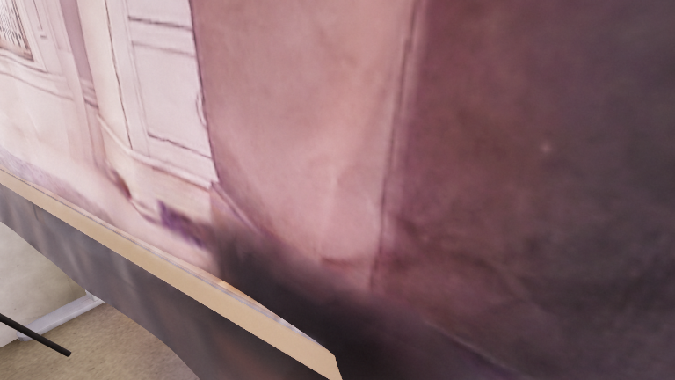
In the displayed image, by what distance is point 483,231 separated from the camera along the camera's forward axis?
141mm

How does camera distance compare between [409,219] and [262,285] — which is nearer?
[409,219]

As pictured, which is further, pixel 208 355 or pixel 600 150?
pixel 208 355

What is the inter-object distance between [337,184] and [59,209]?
13.62 inches

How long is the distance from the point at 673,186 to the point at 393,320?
4.42 inches

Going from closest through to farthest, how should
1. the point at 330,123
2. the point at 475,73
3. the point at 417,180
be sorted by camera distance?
the point at 475,73 → the point at 417,180 → the point at 330,123

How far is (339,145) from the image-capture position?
6.84 inches

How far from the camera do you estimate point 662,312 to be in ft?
0.389

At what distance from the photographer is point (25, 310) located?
1430 millimetres

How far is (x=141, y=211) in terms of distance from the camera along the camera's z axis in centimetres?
30.8

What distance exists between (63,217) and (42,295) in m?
1.345

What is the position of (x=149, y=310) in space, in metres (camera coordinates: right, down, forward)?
(-0.165, 0.106, 0.370)

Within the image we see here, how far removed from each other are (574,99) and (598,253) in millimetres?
45

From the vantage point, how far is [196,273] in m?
0.286

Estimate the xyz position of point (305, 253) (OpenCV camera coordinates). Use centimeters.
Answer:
(-1.6, 3.1, 20.8)

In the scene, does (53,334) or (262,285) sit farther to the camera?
(53,334)

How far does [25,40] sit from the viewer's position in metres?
0.328

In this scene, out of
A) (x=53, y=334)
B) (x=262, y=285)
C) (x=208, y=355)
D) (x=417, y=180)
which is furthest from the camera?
(x=53, y=334)

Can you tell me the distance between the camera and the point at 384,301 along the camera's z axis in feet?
0.594

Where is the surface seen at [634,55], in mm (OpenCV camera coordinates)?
(72, -33, 103)

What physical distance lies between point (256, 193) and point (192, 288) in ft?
0.379

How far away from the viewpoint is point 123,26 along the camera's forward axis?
0.240m

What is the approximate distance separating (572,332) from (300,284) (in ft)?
0.416
